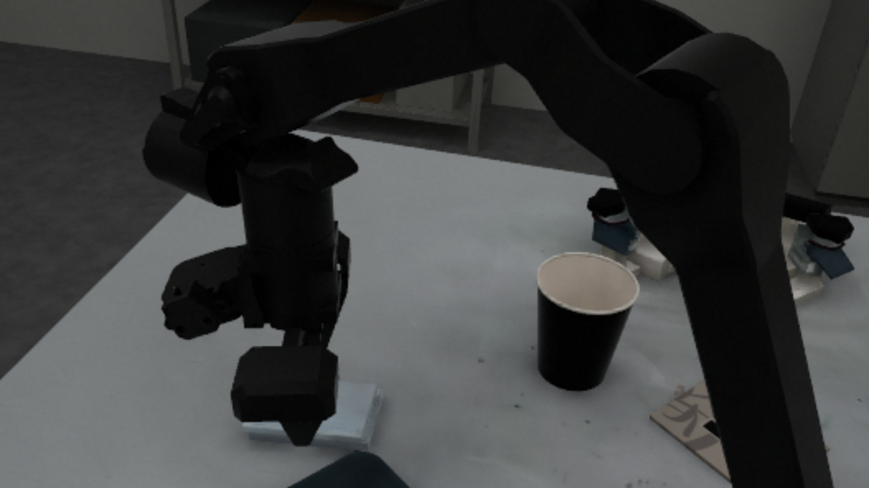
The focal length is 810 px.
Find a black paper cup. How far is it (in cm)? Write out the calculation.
Location: (589, 332)
Edge pixels: (587, 252), (587, 390)
Size in pixels = 390 - 252 = 138 px
Physical size ≈ 12.2 cm
Depth = focal length * physical size / size in pixels = 810 * 12.2 / 138 = 71.6 cm
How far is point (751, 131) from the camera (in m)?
0.309
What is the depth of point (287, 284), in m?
0.519
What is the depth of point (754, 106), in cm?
31.3
